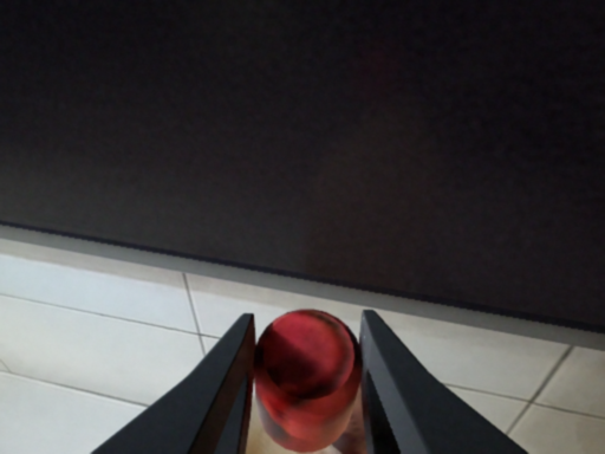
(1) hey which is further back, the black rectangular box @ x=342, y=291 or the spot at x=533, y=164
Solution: The black rectangular box @ x=342, y=291
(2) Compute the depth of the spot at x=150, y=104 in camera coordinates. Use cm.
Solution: 18.6cm
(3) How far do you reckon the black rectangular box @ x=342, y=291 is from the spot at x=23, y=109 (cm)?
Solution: 18.7cm
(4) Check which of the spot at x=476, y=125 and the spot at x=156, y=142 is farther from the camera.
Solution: The spot at x=156, y=142
